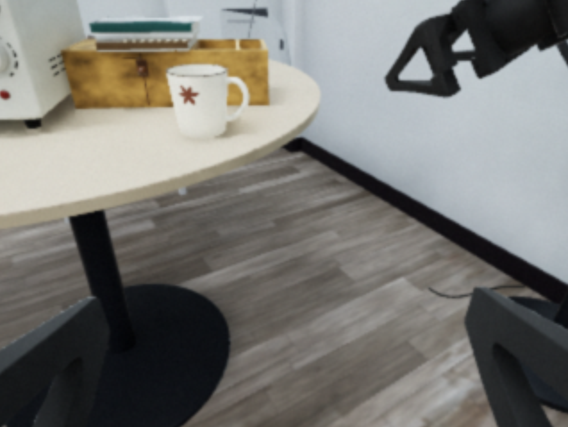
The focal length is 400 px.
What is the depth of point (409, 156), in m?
1.754
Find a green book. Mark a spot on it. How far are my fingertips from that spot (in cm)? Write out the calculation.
Where the fingertips would meet: at (290, 309), depth ≈ 11.1 cm
Green book: at (100, 25), depth ≈ 60.1 cm
Ahead = object depth - fingertip depth = 60.1 - 11.1 = 49.0 cm
Right of the fingertips ≈ -29.3 cm
Down from the fingertips ≈ -30.1 cm
Distance = √(ahead² + right² + down²) = √(49.0² + (-29.3)² + (-30.1)²) = 64.5 cm
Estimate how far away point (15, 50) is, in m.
0.492
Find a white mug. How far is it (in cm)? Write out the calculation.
Position in the image: (204, 88)
Edges: (173, 100), (248, 100)
Apparent size = 248 - 173 = 75 px
True size ≈ 9.6 cm
Distance from the camera = focal length · true size / apparent size = 400 · 9.6 / 75 = 51.2 cm
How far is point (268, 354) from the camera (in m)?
1.153
